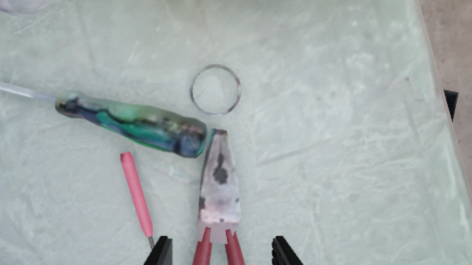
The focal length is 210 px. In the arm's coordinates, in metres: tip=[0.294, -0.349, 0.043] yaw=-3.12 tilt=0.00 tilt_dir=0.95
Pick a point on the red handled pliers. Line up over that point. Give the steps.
Red handled pliers: at (216, 190)
Going straight down, the gripper lands at: (220, 220)
Offset right in the image ≈ -0.002 m
Offset up in the image ≈ 0.024 m
Image right, in the arm's axes = (cos(yaw), sin(yaw)) = (cos(-3.12), sin(-3.12)) = (-1.000, -0.022)
Image up, in the arm's axes = (-sin(yaw), cos(yaw)) = (0.022, -1.000)
Move = offset right × image right + offset up × image up = -0.002 × (-1.000, -0.022) + 0.024 × (0.022, -1.000) = (0.003, -0.024) m
New position = tip + move = (0.294, -0.349) + (0.003, -0.024) = (0.297, -0.373) m
Distance to move = √(0.003² + (-0.024)²) = 0.024 m
Lined up to begin with (within 0.02 m)? 0.024 ≥ 0.02, so no
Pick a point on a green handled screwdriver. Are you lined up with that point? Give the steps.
Green handled screwdriver: at (160, 128)
Going straight down, the gripper lands at: (220, 220)
Offset right in the image ≈ -0.042 m
Offset up in the image ≈ 0.074 m
Image right, in the arm's axes = (cos(yaw), sin(yaw)) = (cos(-3.12), sin(-3.12)) = (-1.000, -0.022)
Image up, in the arm's axes = (-sin(yaw), cos(yaw)) = (0.022, -1.000)
Move = offset right × image right + offset up × image up = -0.042 × (-1.000, -0.022) + 0.074 × (0.022, -1.000) = (0.044, -0.073) m
New position = tip + move = (0.294, -0.349) + (0.044, -0.073) = (0.338, -0.422) m
Distance to move = √(0.044² + (-0.073)²) = 0.085 m
Lined up (within 0.02 m)? 0.085 ≥ 0.02, so no
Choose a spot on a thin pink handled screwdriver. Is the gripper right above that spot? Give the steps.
Thin pink handled screwdriver: at (133, 172)
Going straight down, the gripper lands at: (220, 220)
Offset right in the image ≈ -0.071 m
Offset up in the image ≈ 0.038 m
Image right, in the arm's axes = (cos(yaw), sin(yaw)) = (cos(-3.12), sin(-3.12)) = (-1.000, -0.022)
Image up, in the arm's axes = (-sin(yaw), cos(yaw)) = (0.022, -1.000)
Move = offset right × image right + offset up × image up = -0.071 × (-1.000, -0.022) + 0.038 × (0.022, -1.000) = (0.072, -0.036) m
New position = tip + move = (0.294, -0.349) + (0.072, -0.036) = (0.366, -0.385) m
Distance to move = √(0.072² + (-0.036)²) = 0.080 m
Lined up (within 0.02 m)? 0.080 ≥ 0.02, so no
